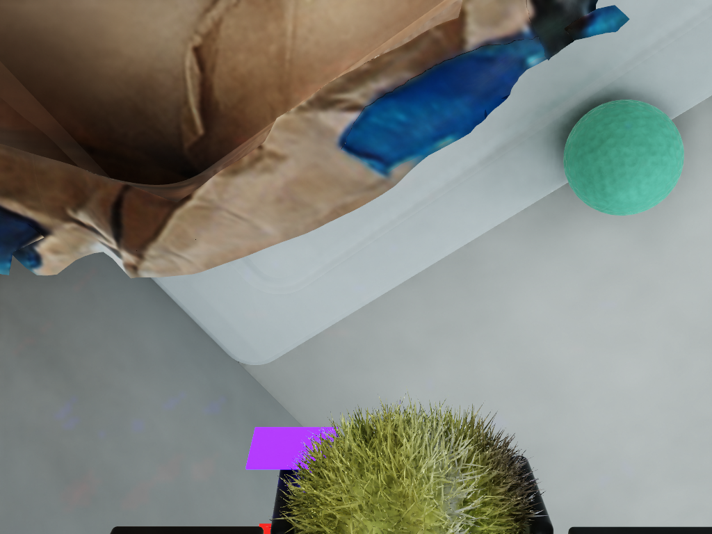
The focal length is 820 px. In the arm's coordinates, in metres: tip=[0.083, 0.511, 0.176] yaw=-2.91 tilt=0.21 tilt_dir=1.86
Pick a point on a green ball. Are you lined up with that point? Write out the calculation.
Green ball: pixel (613, 138)
Going straight down, the gripper lands at: (375, 163)
Offset right in the image ≈ 0.083 m
Offset up in the image ≈ 0.024 m
Image right, in the arm's axes = (cos(yaw), sin(yaw)) = (cos(-2.91), sin(-2.91)) = (-0.973, -0.230)
Image up, in the arm's axes = (-sin(yaw), cos(yaw)) = (0.230, -0.973)
Move = offset right * image right + offset up * image up = 0.083 * (-0.973, -0.230) + 0.024 * (0.230, -0.973) = (-0.075, -0.042) m
Goal = tip + move = (0.083, 0.511) + (-0.075, -0.042) = (0.008, 0.469) m
Length of the move = sqrt((-0.075)^2 + (-0.042)^2) = 0.086 m
Lined up (within 0.02 m)? 0.086 >= 0.02, so no
